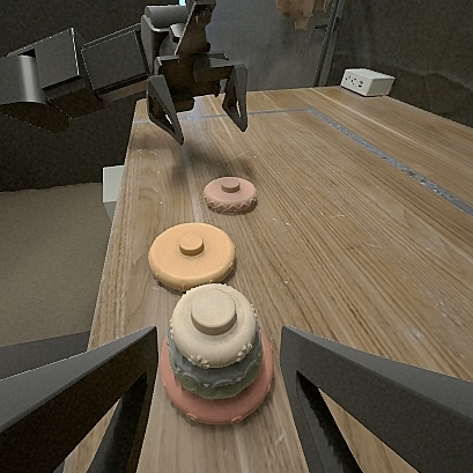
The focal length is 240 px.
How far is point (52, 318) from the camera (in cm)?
118.9
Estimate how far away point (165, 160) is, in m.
0.448
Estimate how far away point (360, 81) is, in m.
0.715
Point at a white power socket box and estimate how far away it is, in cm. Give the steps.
Pixel: (378, 87)
Opposite edges: (343, 76), (389, 90)
Apparent size = √((389 - 343)² + (90 - 76)²) = 48 px
Real size ≈ 14.6 cm
Distance from the camera = focal length · real size / apparent size = 240 · 14.6 / 48 = 73.0 cm
